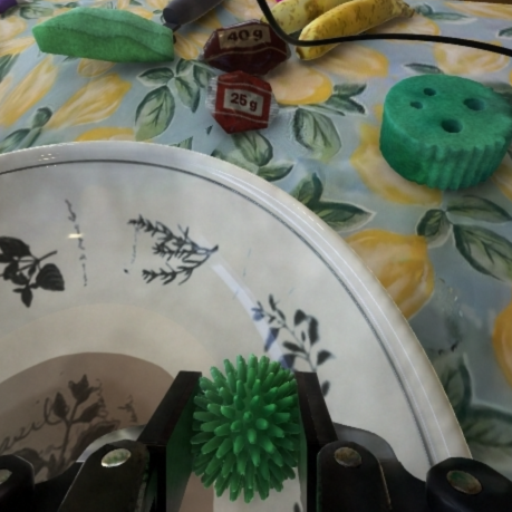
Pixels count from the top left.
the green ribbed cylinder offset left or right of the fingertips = 14.0 centimetres to the right
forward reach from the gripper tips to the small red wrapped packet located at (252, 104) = 19.2 centimetres
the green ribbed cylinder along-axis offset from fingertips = 14.9 centimetres
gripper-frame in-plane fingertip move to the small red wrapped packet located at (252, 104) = 0.9 centimetres to the left and 16.4 centimetres up
